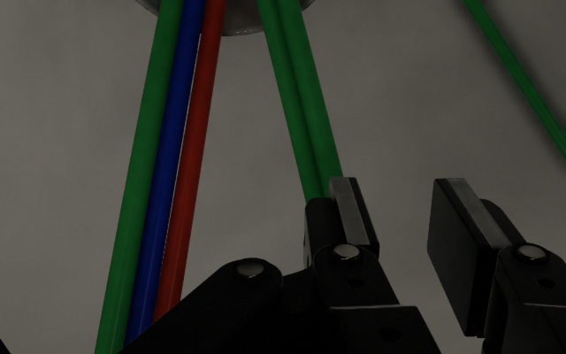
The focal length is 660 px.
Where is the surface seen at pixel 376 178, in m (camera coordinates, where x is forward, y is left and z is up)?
(0.421, -0.060, -0.001)

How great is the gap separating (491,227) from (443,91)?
25.7cm

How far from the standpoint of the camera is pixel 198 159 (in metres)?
0.23

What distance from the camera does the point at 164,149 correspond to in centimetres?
22.8

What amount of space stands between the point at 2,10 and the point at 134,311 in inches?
8.28

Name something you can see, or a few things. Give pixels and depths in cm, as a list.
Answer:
- red straw (179, 210): 22.5 cm
- green straw (556, 132): 39.4 cm

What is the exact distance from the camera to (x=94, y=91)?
37.6 centimetres

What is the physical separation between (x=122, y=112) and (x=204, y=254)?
0.12m

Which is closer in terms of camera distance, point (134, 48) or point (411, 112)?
point (134, 48)

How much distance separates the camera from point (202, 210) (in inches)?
17.01

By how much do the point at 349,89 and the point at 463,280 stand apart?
25.0cm

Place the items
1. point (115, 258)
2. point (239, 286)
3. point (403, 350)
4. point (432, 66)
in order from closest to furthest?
1. point (403, 350)
2. point (239, 286)
3. point (115, 258)
4. point (432, 66)

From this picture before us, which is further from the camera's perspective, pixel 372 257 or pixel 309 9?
pixel 309 9

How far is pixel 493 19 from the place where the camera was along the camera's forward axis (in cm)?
35.7

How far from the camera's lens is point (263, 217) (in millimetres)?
437

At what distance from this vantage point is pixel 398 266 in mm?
470

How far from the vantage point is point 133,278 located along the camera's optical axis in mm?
214

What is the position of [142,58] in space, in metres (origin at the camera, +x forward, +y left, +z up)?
(0.365, 0.078, 0.065)
